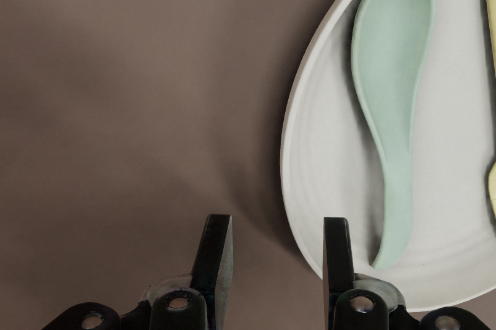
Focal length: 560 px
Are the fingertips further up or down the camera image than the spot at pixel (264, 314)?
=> up
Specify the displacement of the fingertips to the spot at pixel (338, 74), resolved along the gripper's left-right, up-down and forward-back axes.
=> 2.3 cm to the right, 2.8 cm up, 7.8 cm forward
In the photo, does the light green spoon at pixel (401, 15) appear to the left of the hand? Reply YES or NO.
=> NO
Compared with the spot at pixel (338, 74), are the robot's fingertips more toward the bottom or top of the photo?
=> bottom
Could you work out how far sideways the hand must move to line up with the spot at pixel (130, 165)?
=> 5.9 cm to the left
